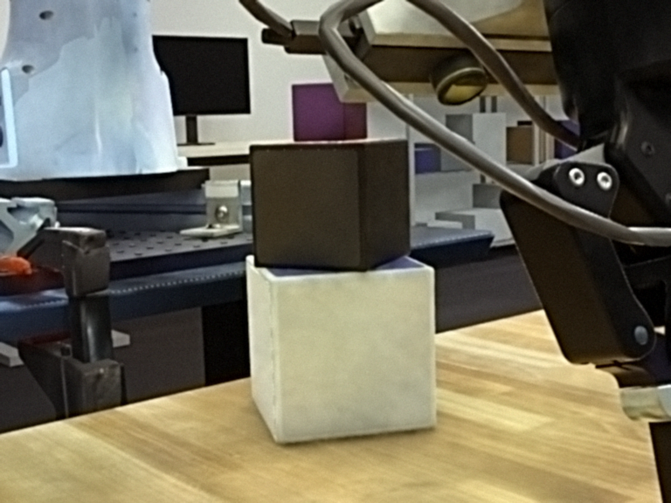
Q: Now determine: the white cube @ (317, 356) or point (17, 150), which is farther from the camera?
A: Point (17, 150).
Q: What is the depth value of point (646, 322)?
A: 11.1 in.
Q: Which is nearest the camera out of point (414, 478) and point (197, 265)?
A: Point (414, 478).
Q: Which is closer to where the photo was taken from, point (72, 46) or point (198, 498)?
A: Point (198, 498).
Q: What's the camera's distance to point (430, 403)?
A: 17.0 in.
